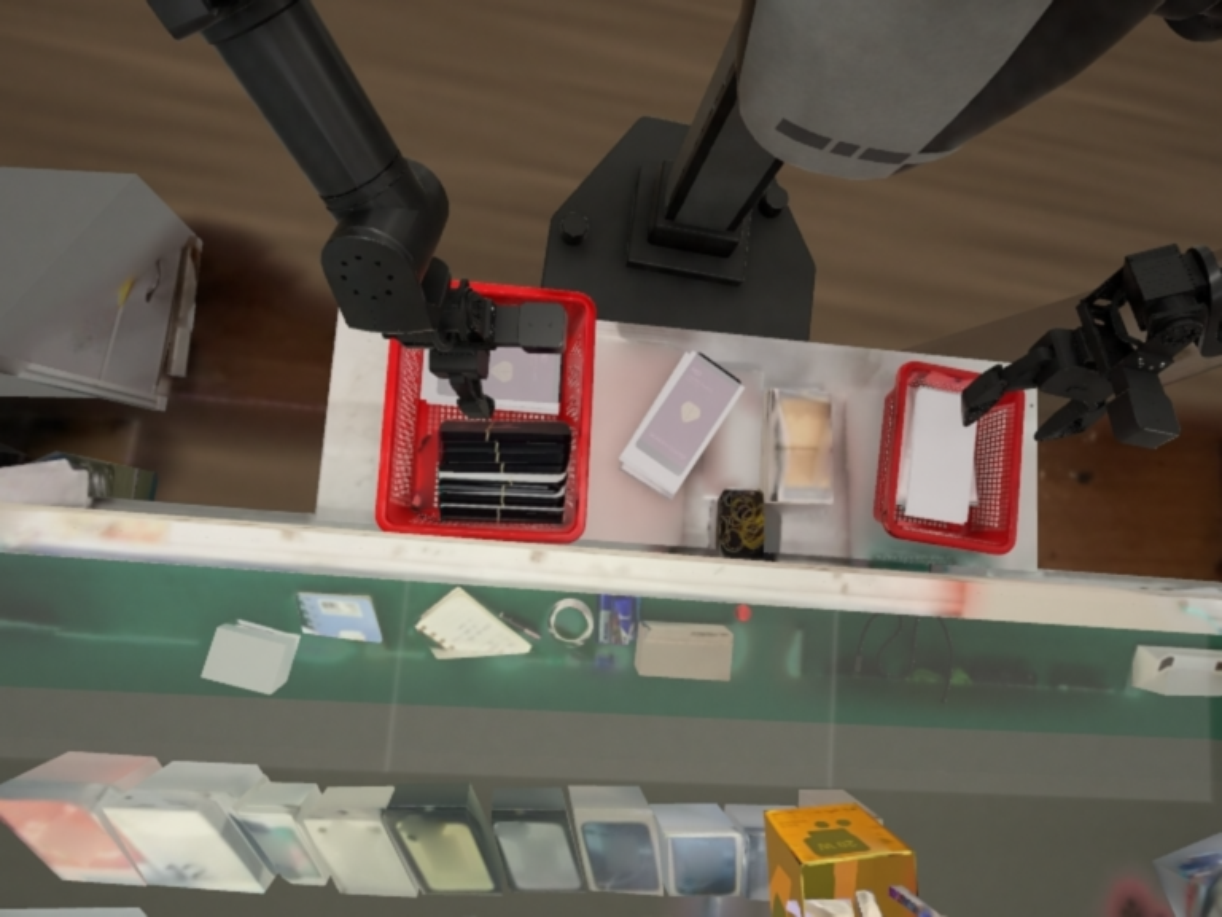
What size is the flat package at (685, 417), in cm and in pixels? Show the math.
Real size ≈ 17.3 cm
Opposite edges: (649, 472), (719, 369)
Size in the image = sqrt((719 - 649)^2 + (472 - 369)^2) = 125 px
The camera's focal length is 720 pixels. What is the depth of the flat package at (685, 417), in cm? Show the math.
Distance = focal length * real size / size in the image = 720 * 17.3 / 125 = 99.6 cm
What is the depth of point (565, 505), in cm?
92.9
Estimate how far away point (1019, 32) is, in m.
0.52
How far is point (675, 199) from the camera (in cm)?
132.4
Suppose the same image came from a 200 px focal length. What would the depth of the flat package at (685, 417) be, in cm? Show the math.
Distance = focal length * real size / size in the image = 200 * 17.3 / 125 = 27.7 cm
